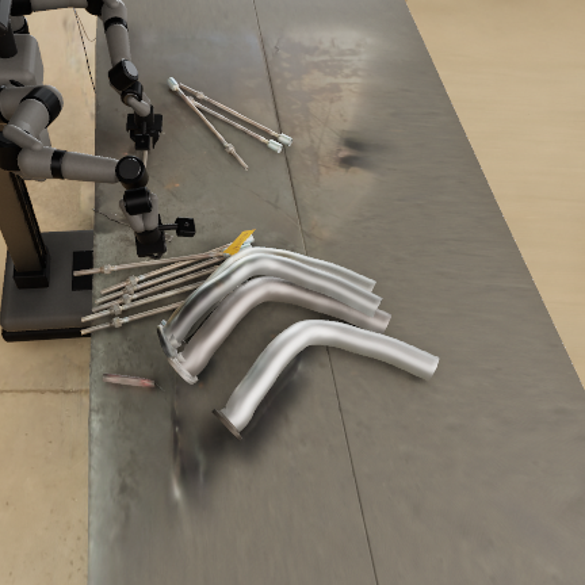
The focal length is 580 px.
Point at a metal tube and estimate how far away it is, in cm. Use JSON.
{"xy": [229, 253], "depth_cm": 155.1}
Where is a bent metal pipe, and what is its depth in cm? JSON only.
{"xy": [289, 268], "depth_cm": 144.6}
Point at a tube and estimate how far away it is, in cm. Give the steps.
Location: (132, 290)
Opposite edges: (96, 302), (219, 255)
Apparent size = sqrt((219 - 96)^2 + (302 - 255)^2) = 132 px
Actual size ≈ 35.2 cm
Depth = focal length * actual size / apparent size = 580 * 35.2 / 132 = 154.7 cm
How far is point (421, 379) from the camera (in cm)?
142.0
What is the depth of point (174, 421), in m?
1.334
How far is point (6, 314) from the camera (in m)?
2.297
